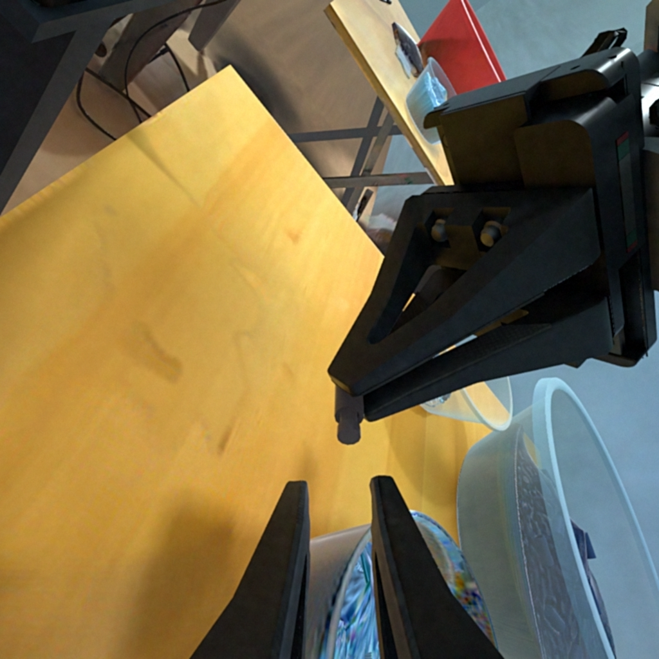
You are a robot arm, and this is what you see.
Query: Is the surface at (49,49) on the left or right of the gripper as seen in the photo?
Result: Left!
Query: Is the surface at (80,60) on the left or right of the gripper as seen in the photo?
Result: Left!
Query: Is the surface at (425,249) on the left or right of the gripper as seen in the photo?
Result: Right!
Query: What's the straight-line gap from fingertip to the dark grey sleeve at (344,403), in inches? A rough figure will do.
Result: Around 1 in to the dark grey sleeve at (344,403).
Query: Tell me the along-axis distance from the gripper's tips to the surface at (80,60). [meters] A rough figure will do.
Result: Around 0.30 m to go.
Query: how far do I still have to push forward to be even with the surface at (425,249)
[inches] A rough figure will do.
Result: Roughly 3 in.
